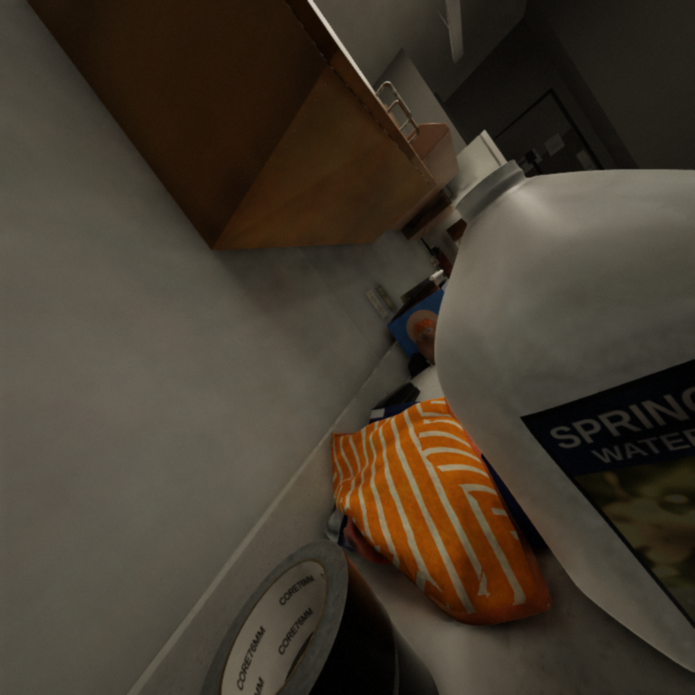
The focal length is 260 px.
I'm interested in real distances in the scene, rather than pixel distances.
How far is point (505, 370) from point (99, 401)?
1.216 feet

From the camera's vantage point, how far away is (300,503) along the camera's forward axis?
1.200ft

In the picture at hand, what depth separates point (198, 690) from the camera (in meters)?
0.222

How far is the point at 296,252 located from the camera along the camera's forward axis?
713mm

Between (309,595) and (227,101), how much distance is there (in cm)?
59.3

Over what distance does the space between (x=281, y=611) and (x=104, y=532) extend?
0.176m

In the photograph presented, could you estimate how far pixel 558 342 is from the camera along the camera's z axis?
0.095 m

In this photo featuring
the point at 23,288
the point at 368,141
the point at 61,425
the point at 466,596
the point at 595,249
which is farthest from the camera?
the point at 368,141

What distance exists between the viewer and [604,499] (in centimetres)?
10.3

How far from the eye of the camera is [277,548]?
317 millimetres

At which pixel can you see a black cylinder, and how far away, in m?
(421,680), 0.163 m

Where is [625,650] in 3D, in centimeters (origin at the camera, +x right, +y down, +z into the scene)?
(15.0, 16.3, 14.2)

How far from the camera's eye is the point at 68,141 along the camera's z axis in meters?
0.393

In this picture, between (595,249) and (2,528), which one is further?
(2,528)

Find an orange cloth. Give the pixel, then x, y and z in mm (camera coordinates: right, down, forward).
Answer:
(412, 475), at (65, 128, 264)

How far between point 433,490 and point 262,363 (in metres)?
0.324

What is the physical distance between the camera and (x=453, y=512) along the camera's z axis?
23.0 cm

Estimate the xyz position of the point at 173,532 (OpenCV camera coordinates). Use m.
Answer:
(-0.178, 0.189, 0.270)

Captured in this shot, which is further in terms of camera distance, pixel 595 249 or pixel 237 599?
pixel 237 599
